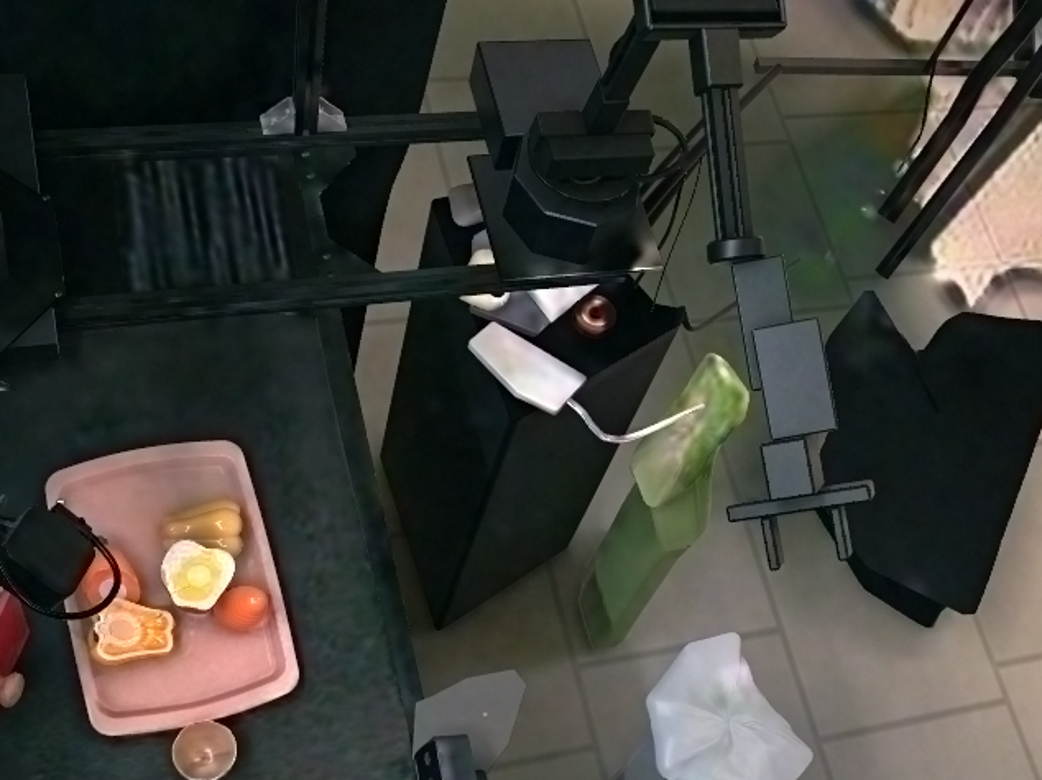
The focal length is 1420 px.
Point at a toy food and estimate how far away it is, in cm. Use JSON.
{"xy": [183, 565], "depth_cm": 104.5}
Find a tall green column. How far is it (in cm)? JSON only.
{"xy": [658, 537], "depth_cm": 161.5}
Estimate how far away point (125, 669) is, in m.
1.02
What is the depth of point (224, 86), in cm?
125.4
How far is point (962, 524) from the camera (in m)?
1.99
